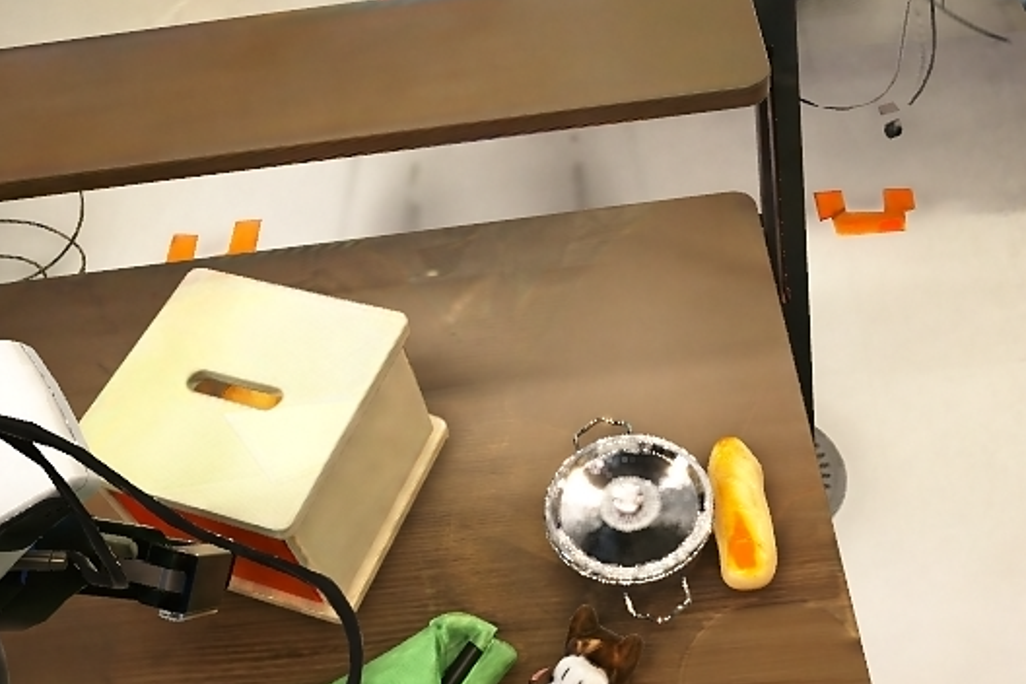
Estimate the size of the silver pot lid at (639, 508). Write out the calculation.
Actual span ≈ 9.9 cm
Opposite edges: (544, 508), (714, 508)
Span in pixels = 714 - 544 = 170 px
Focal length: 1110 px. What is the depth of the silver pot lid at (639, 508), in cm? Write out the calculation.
Distance from the camera = focal length · actual span / span in pixels = 1110 · 9.9 / 170 = 64.6 cm
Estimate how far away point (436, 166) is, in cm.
191.8
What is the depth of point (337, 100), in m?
0.712
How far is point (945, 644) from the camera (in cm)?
137.2
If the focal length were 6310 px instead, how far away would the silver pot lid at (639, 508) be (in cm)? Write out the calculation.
Distance from the camera = focal length · actual span / span in pixels = 6310 · 9.9 / 170 = 367.5 cm
